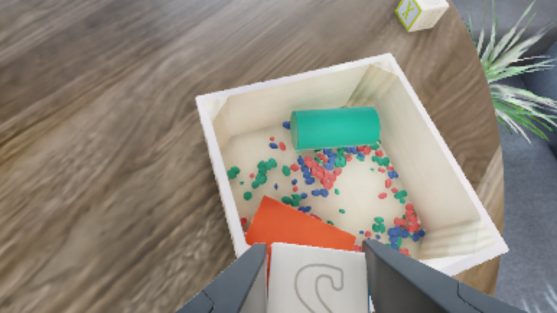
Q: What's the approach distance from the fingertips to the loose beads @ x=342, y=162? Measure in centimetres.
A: Approximately 12.9 centimetres.
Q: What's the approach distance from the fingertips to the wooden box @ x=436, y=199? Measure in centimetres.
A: Approximately 9.5 centimetres.
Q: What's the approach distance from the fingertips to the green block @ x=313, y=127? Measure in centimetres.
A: Approximately 11.5 centimetres.
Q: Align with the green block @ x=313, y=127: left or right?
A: Hmm, right.
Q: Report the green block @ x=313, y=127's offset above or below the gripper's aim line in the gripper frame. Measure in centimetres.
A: The TCP, moving up or down in the gripper's frame to center on the green block @ x=313, y=127, needs to go 2.8 centimetres up.
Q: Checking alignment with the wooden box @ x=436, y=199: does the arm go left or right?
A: Hmm, right.
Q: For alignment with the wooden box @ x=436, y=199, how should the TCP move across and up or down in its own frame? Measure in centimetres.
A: Go 9.0 centimetres to the right and 1.6 centimetres down.
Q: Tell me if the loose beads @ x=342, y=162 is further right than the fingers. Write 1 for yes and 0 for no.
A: 1
